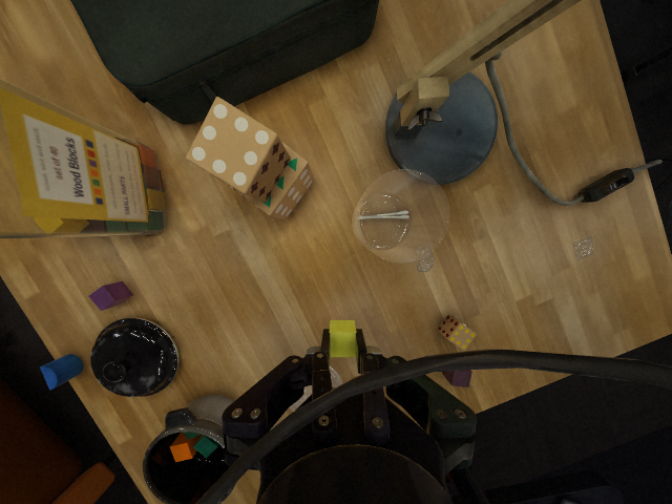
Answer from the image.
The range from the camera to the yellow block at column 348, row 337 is 18.9 centimeters.
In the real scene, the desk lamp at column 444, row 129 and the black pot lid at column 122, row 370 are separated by 53.5 centimeters, point to point.
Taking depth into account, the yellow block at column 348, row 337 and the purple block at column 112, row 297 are 32.3 centimeters apart.
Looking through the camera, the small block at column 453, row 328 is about 27.5 centimeters away.
